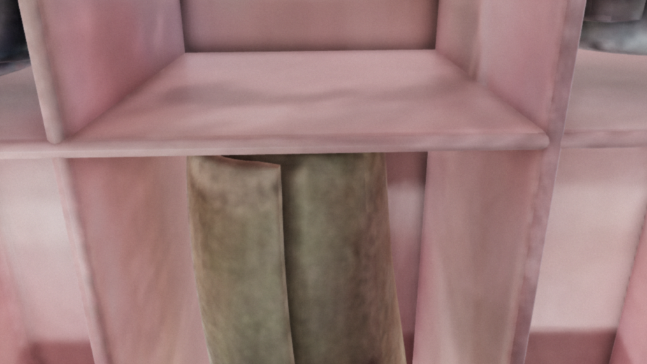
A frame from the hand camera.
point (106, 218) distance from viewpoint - 0.076m
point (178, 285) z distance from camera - 0.116m
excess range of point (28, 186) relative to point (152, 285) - 0.040m
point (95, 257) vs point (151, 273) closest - Point (95, 257)
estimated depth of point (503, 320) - 0.081m
